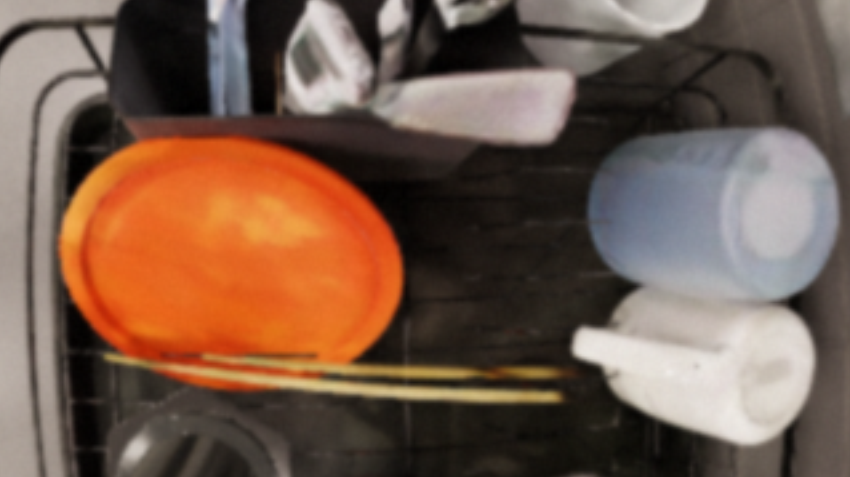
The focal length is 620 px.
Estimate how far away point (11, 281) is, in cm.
33.3
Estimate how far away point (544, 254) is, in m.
0.364
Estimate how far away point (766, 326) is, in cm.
23.3
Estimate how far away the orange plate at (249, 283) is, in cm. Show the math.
Real span: about 15.0 cm
Edge pixels: (61, 233), (402, 271)
Span in pixels = sqrt((402 - 61)^2 + (271 - 233)^2) = 343 px
Depth = focal length * real span / span in pixels = 620 * 15.0 / 343 = 27.1 cm
